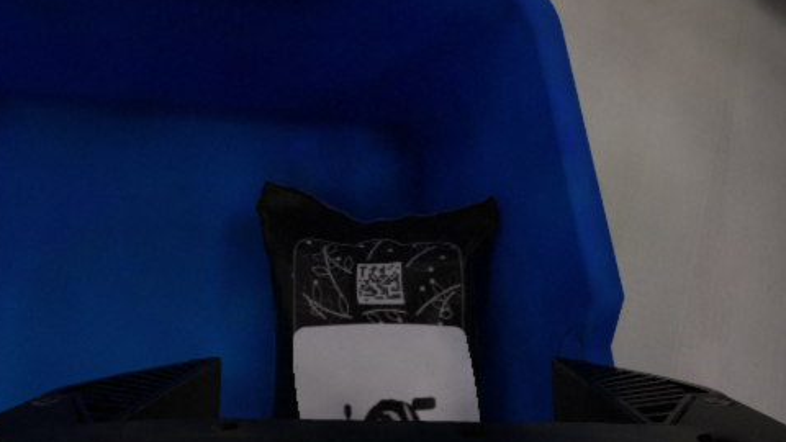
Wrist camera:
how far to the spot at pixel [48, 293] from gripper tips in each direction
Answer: The spot at pixel [48, 293] is 11.0 cm left, 2.7 cm up and 1.4 cm forward.
